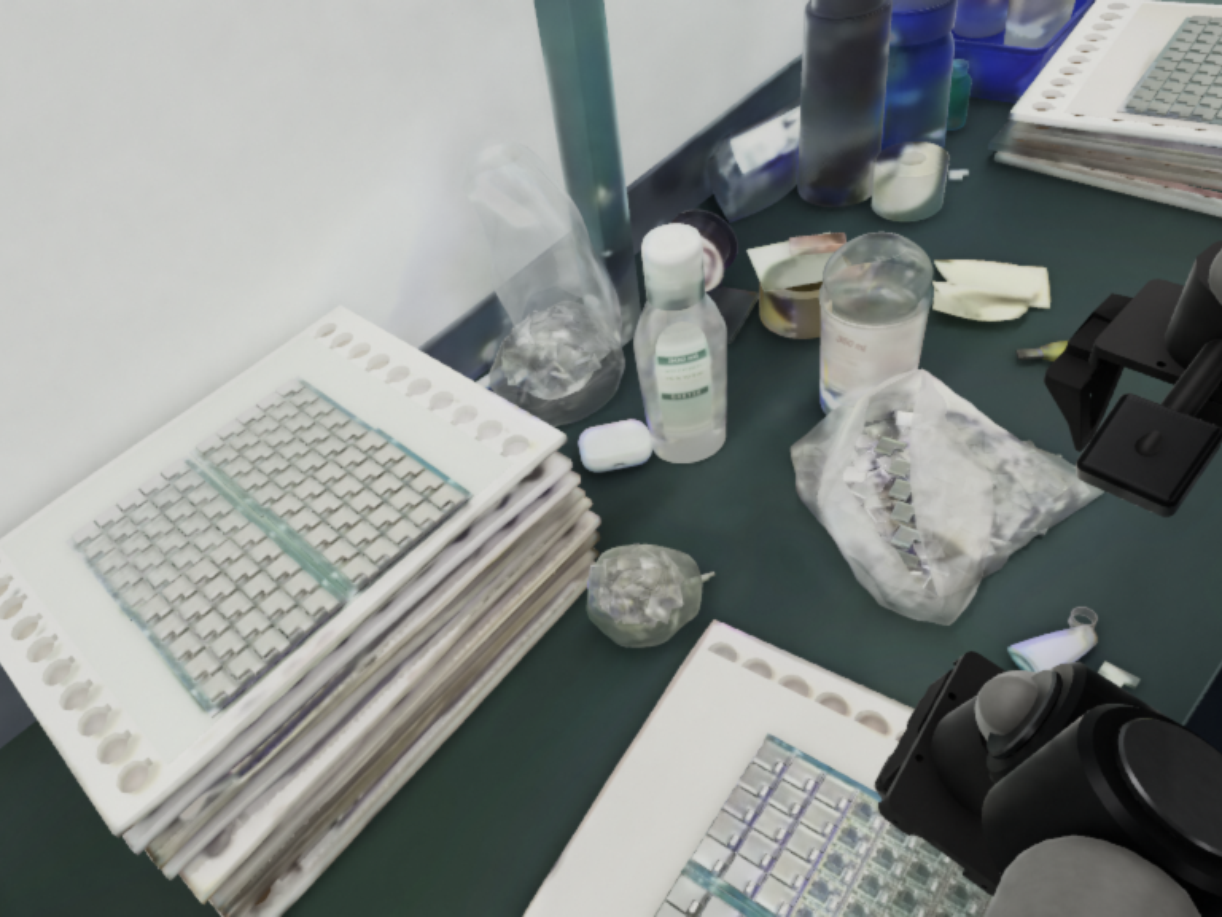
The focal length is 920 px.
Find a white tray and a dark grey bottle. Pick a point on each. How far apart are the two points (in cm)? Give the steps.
White tray: pixel (847, 699), depth ≈ 64.0 cm
Dark grey bottle: pixel (840, 69), depth ≈ 94.5 cm
Offset across the image ≈ 57.7 cm
Depth offset = 94.5 − 64.0 = 30.5 cm
Total distance = √(offset across the image² + depth offset²) = √(57.7² + 30.5²) = 65.3 cm
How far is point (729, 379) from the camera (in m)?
0.90
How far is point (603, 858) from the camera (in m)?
0.60
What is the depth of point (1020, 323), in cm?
86.9
